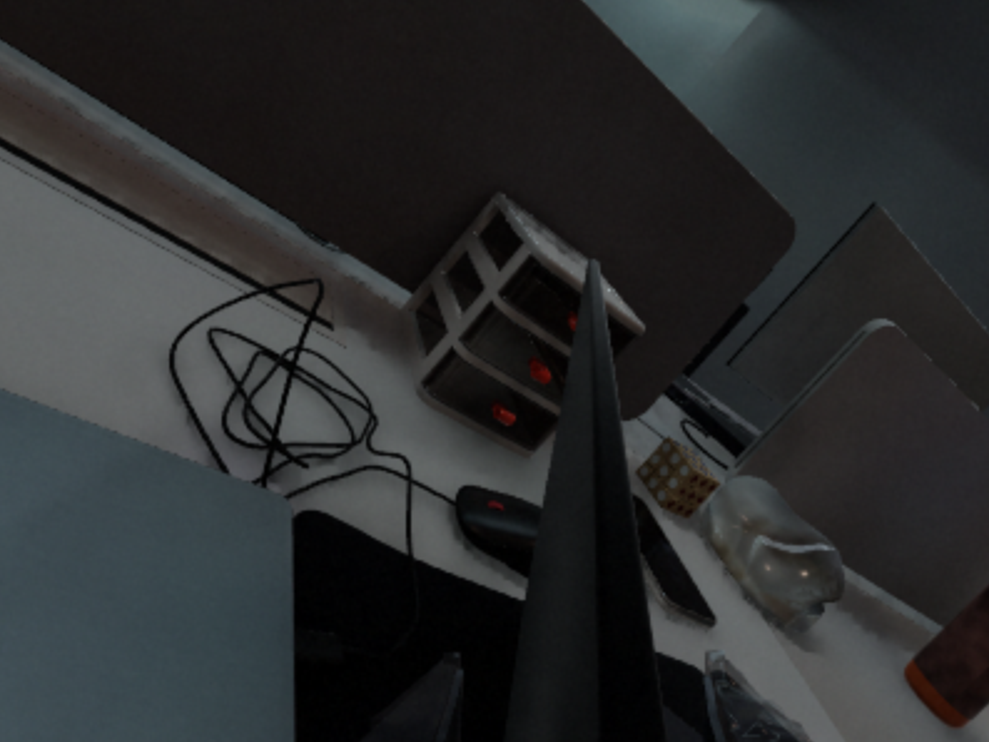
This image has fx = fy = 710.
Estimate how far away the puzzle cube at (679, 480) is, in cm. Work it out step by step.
Physical span: about 8.0 cm
Opposite edges: (651, 453), (702, 503)
Apparent span = sqrt((702 - 651)^2 + (503 - 453)^2) = 71 px
Distance from the camera = focal length * physical span / apparent span = 710 * 8.0 / 71 = 80.0 cm
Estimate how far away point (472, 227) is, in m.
0.690
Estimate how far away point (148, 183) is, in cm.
55.4
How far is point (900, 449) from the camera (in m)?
1.058
